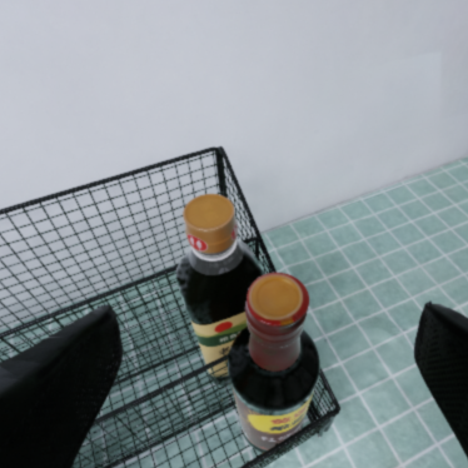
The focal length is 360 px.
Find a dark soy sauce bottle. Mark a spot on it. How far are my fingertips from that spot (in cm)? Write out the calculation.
Where the fingertips would meet: pixel (268, 332), depth ≈ 12.0 cm
Dark soy sauce bottle: pixel (268, 349), depth ≈ 19.5 cm
Forward = object depth - fingertip depth = 19.5 - 12.0 = 7.5 cm
Right of the fingertips ≈ 0.1 cm
Down from the fingertips ≈ 3.0 cm
Straight-line distance = √(forward² + right² + down²) = √(7.5² + 0.1² + 3.0²) = 8.1 cm
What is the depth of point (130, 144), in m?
0.375
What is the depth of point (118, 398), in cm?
41.8
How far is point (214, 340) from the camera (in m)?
0.297
